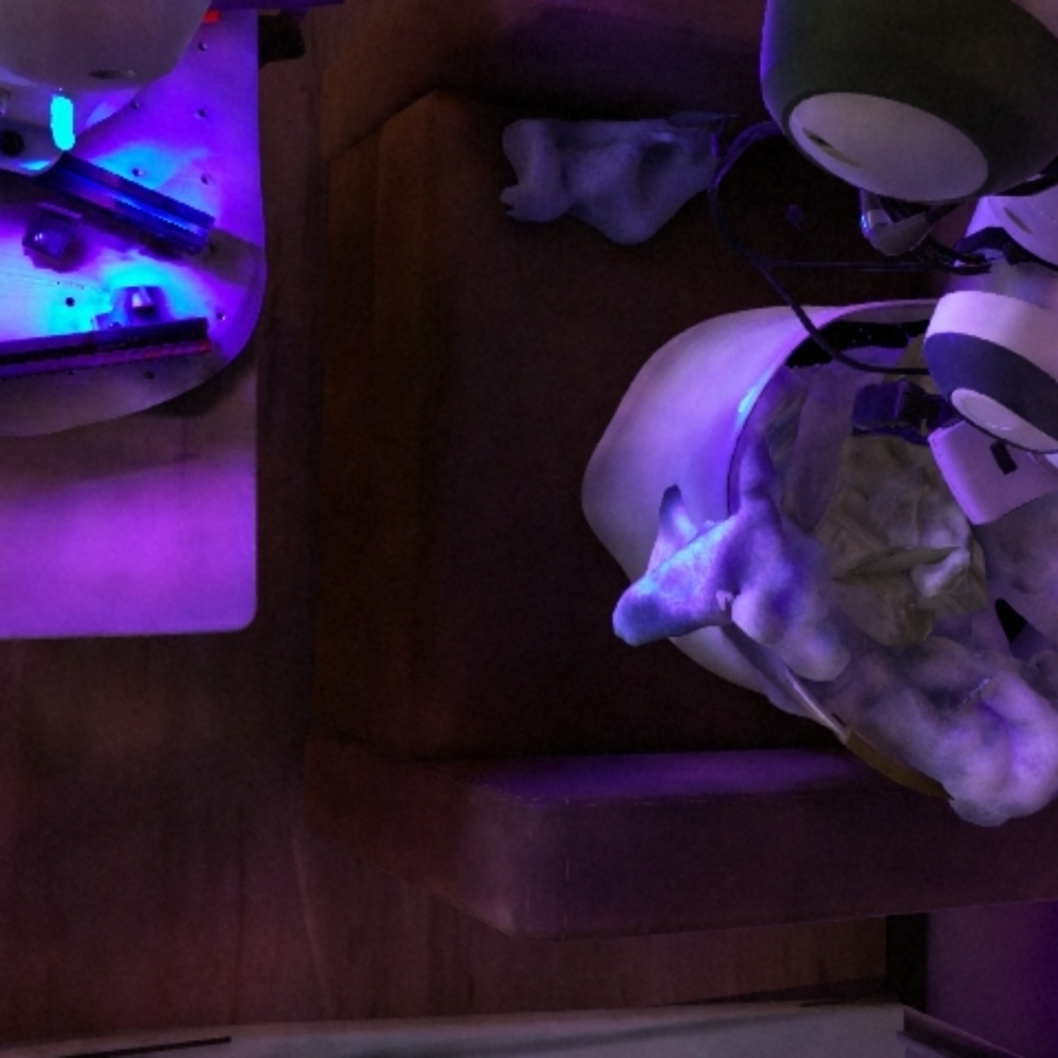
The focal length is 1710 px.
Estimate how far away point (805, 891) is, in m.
1.296
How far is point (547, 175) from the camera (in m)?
1.380
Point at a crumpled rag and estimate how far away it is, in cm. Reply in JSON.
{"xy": [613, 159], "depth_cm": 139.6}
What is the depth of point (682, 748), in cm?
152.5
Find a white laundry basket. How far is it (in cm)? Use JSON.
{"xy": [699, 393], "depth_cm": 127.2}
